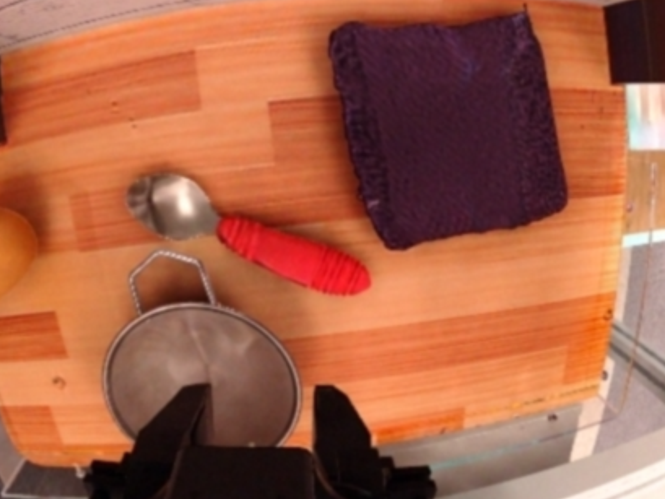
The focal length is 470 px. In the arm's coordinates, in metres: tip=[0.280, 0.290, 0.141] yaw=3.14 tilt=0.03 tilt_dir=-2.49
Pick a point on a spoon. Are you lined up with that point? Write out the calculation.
Spoon: at (285, 257)
Spot straight below the gripper: (264, 334)
Offset right in the image ≈ 0.011 m
Offset up in the image ≈ 0.037 m
Image right, in the arm's axes = (cos(yaw), sin(yaw)) = (cos(3.14), sin(3.14)) = (-1.000, 0.002)
Image up, in the arm's axes = (-sin(yaw), cos(yaw)) = (-0.002, -1.000)
Move = offset right · image right + offset up · image up = 0.011 · (-1.000, 0.002) + 0.037 · (-0.002, -1.000) = (-0.011, -0.037) m
Goal = tip + move = (0.280, 0.290) + (-0.011, -0.037) = (0.269, 0.253) m
Distance to move = √((-0.011)² + (-0.037)²) = 0.039 m
Lined up (within 0.02 m)? 0.039 ≥ 0.02, so no
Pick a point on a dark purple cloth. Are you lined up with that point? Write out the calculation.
Dark purple cloth: at (459, 119)
Spot straight below the gripper: (264, 334)
Offset right in the image ≈ 0.092 m
Offset up in the image ≈ 0.103 m
Image right, in the arm's axes = (cos(yaw), sin(yaw)) = (cos(3.14), sin(3.14)) = (-1.000, 0.002)
Image up, in the arm's axes = (-sin(yaw), cos(yaw)) = (-0.002, -1.000)
Move = offset right · image right + offset up · image up = 0.092 · (-1.000, 0.002) + 0.103 · (-0.002, -1.000) = (-0.092, -0.103) m
Goal = tip + move = (0.280, 0.290) + (-0.092, -0.103) = (0.188, 0.187) m
Distance to move = √((-0.092)² + (-0.103)²) = 0.138 m
Lined up (within 0.02 m)? 0.138 ≥ 0.02, so no
